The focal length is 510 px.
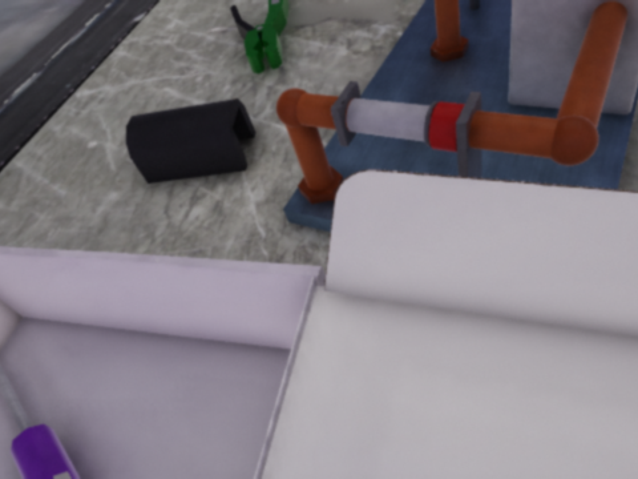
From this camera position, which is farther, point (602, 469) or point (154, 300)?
point (154, 300)

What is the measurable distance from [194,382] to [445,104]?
0.18 metres

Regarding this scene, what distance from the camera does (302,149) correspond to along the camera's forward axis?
0.893 ft

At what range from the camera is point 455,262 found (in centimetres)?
17.2

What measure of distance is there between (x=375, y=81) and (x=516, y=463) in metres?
0.28

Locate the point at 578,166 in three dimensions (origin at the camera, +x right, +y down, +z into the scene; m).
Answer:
(0.139, -0.039, 0.265)

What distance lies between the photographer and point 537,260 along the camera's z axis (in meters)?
0.16

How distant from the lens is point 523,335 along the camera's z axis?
0.571 ft

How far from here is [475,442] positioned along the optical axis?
0.15 meters

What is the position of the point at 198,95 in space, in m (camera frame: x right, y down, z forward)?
(-0.102, -0.123, 0.435)

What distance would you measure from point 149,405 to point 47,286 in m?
0.08

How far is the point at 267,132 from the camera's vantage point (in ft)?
1.23

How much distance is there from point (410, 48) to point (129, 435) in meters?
0.32

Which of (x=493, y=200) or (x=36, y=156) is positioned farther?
(x=36, y=156)

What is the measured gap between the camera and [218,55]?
0.47 meters

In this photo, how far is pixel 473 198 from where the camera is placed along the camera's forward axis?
0.16 m

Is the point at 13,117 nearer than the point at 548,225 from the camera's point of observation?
No

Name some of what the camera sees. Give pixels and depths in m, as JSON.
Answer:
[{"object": "black curved shell", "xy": [201, 144], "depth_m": 0.338}, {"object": "red band", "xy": [443, 133], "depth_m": 0.215}]
